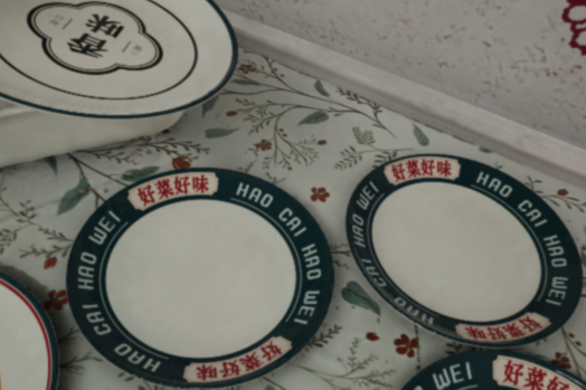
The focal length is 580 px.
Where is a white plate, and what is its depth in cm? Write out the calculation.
Location: (189, 246)
Edge pixels: (66, 278), (334, 278)
Apparent size = 334 - 66 = 268 px
True size ≈ 17.8 cm
Depth = focal length × true size / apparent size = 580 × 17.8 / 268 = 38.5 cm
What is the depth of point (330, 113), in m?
0.549
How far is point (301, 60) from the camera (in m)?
0.619
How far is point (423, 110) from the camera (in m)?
0.587
